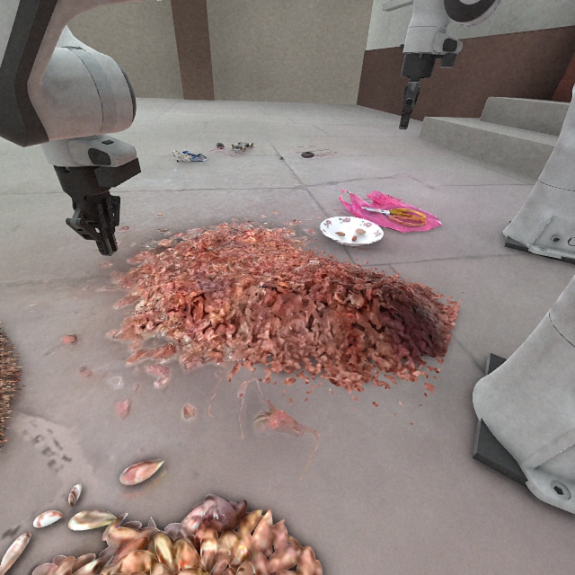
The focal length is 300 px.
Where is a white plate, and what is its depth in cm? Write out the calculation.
Location: (348, 225)
Opposite edges: (321, 231), (382, 231)
Span in the image = 382 - 321 = 61 px
Physical span: about 15.2 cm
Distance = focal length * physical span / span in the image = 300 * 15.2 / 61 = 74.8 cm
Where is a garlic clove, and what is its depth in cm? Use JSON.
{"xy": [145, 466], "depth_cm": 29.2}
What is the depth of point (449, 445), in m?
0.33
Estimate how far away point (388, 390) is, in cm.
38.9
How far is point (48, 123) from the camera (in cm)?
34.2
